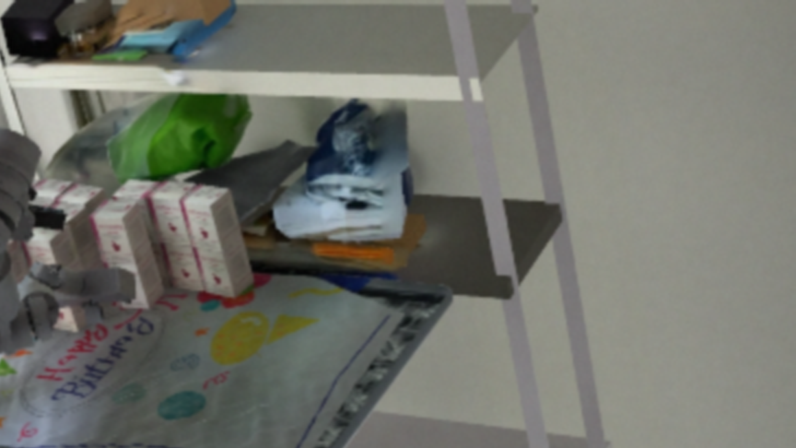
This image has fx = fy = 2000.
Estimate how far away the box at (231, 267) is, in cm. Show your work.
Real span ≈ 8.6 cm
Edges: (201, 275), (249, 263)
Span in pixels = √((249 − 201)² + (275 − 263)²) = 49 px
Depth = focal length × real span ÷ span in pixels = 2000 × 8.6 ÷ 49 = 351.0 cm
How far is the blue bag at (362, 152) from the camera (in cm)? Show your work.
Real span ≈ 18.0 cm
Edges: (310, 152), (408, 152)
Span in pixels = 408 − 310 = 98 px
Depth = focal length × real span ÷ span in pixels = 2000 × 18.0 ÷ 98 = 367.3 cm
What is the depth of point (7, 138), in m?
2.623
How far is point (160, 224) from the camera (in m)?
3.489
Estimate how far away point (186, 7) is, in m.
3.564
